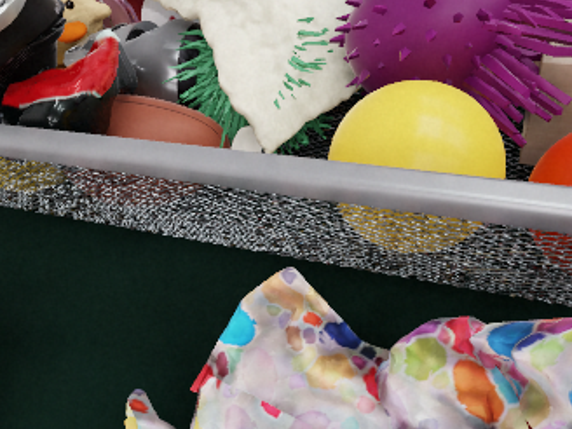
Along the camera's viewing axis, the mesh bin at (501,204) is 4.5 in out.
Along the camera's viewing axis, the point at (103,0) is 11.1 in out.
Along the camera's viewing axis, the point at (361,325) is 7.3 in out.
